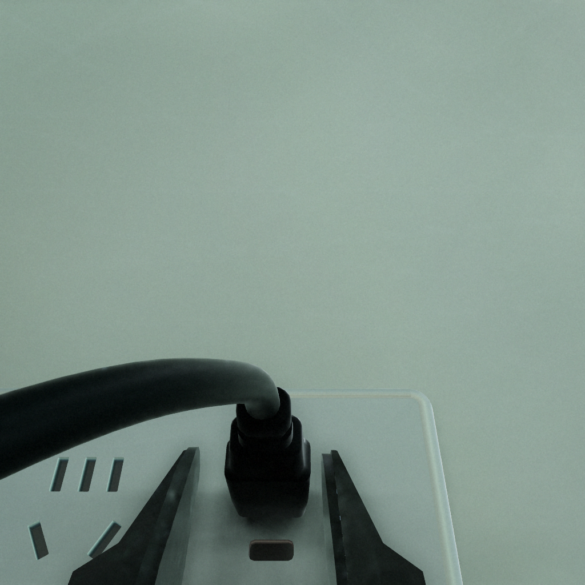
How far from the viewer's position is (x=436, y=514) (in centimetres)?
12.1

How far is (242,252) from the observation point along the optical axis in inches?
6.93

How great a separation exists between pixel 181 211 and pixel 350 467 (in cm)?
10.3

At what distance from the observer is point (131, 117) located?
0.22 metres

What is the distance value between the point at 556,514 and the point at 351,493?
0.06 meters

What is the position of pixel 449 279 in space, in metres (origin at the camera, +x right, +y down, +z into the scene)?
(0.047, -0.004, 0.169)

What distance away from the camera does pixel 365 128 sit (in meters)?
0.22

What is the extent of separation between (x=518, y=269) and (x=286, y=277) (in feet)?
0.23

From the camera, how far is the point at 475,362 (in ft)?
0.49

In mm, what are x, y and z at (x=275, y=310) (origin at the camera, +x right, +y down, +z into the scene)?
(-5, 5, 161)

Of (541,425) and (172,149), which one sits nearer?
(541,425)

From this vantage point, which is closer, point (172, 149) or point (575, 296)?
point (575, 296)

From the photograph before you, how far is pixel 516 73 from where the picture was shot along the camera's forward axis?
0.24m

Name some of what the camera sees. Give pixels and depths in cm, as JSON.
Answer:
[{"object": "black usb cable", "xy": [112, 393], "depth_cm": 4.4}, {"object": "usb cable plug", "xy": [256, 488], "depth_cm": 10.4}]

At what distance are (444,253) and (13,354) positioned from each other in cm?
12.8

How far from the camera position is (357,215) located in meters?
0.19

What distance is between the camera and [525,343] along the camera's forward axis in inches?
6.07

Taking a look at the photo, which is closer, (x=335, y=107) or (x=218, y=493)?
(x=218, y=493)
